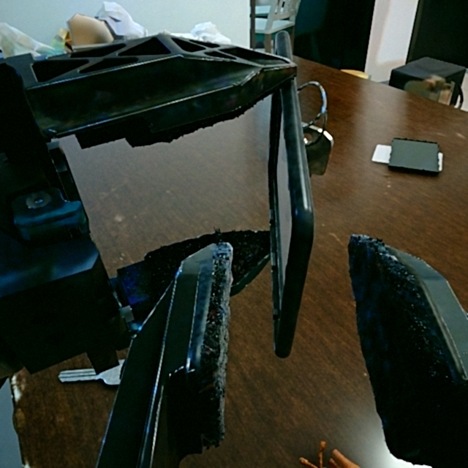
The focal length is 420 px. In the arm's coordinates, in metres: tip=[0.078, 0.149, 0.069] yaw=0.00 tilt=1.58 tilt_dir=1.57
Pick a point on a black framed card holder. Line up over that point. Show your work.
Black framed card holder: pixel (289, 224)
Going straight down, the gripper lands at: (284, 334)
Error right in the image ~ 0.002 m
Error up in the image ~ 0.018 m
Image right, in the arm's axes = (cos(yaw), sin(yaw)) = (cos(0.00), sin(0.00)) = (1.000, 0.000)
Image up, in the arm's axes = (-sin(yaw), cos(yaw)) = (0.000, 1.000)
Move = error right * image right + error up * image up = 0.002 * (1.000, 0.000) + 0.018 * (0.000, 1.000) = (0.002, 0.018) m
New position = tip + move = (0.078, 0.149) + (0.002, 0.018) = (0.080, 0.167) m
Length of the move = sqrt(0.002**2 + 0.018**2) = 0.018 m
Lined up already (within 0.02 m)? 0.018 < 0.02, so yes
